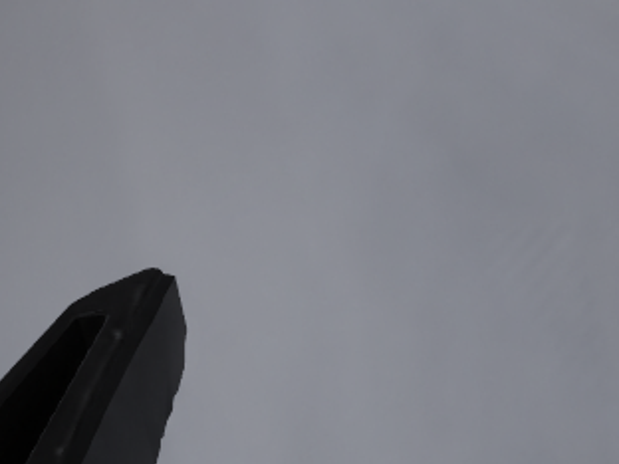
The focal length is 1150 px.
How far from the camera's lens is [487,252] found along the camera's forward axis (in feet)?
1.012

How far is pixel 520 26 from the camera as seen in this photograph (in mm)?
329

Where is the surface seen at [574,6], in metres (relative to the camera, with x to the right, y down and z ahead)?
(0.076, -0.065, 0.329)

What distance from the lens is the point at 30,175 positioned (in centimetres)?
33.3

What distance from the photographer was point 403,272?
310 mm

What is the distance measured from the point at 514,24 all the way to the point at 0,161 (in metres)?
0.148

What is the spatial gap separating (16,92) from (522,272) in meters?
0.151

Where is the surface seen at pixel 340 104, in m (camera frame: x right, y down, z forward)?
(0.009, -0.036, 0.328)

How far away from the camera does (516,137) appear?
1.044 ft

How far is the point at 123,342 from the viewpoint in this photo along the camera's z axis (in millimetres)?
114

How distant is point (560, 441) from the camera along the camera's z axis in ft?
0.949

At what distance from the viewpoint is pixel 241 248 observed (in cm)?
31.8

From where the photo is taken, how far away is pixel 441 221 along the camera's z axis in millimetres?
313

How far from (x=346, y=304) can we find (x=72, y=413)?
208 mm

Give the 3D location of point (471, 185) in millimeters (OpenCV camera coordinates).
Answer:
(44, -13, 315)
